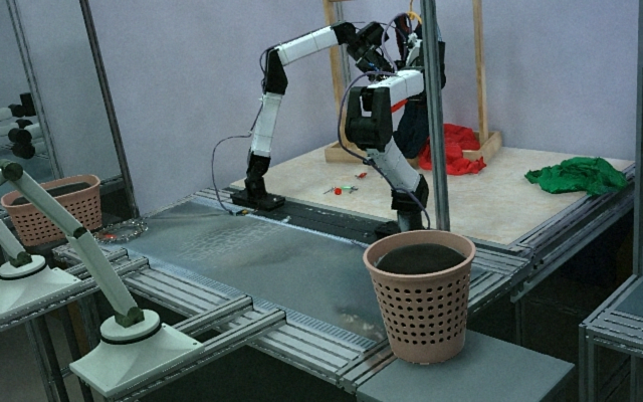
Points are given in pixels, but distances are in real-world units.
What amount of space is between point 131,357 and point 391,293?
0.477 meters

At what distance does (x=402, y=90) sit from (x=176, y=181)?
39.94 inches

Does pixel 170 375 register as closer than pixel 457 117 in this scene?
Yes

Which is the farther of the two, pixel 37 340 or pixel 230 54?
pixel 37 340

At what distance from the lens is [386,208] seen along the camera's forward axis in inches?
80.38

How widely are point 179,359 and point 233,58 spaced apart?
1411 mm

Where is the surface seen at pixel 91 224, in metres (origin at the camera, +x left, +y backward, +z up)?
(0.713, -2.189, -0.073)

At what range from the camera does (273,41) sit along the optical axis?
101.88 inches

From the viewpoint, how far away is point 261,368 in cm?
161.4

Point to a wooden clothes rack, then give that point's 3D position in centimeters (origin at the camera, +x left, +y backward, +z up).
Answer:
[484,135], at (-54.1, -233.3, 21.8)

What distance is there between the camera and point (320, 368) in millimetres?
1317

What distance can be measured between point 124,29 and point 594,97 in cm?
146.1

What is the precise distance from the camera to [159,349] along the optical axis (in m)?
1.286

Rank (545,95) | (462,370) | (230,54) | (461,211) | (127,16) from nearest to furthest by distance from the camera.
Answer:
1. (462,370)
2. (461,211)
3. (127,16)
4. (545,95)
5. (230,54)

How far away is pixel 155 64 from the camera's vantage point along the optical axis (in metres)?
2.247

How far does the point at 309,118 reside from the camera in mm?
2777

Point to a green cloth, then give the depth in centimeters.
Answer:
(553, 181), 198.7 centimeters

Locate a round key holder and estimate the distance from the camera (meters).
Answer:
[139,227], 2.135 meters

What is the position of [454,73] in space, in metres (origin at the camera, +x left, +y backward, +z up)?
(-0.476, -2.518, 0.454)

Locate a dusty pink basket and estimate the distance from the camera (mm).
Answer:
(437, 354), 1264 mm

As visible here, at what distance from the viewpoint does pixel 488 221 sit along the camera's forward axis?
185.4cm
